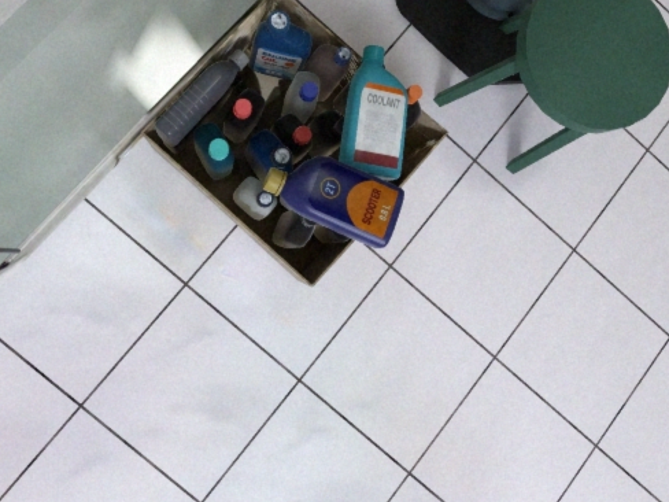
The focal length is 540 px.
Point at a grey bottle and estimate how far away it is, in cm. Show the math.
Location: (207, 95)
Endpoints: (161, 138), (234, 60)
Size in the image = √((234 - 161)² + (138 - 60)²) = 107 px
Actual size ≈ 19.7 cm
Distance = focal length · actual size / size in the image = 540 · 19.7 / 107 = 99.4 cm
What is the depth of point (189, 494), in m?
1.066
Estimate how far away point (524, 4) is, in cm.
117.9
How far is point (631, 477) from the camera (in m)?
1.198
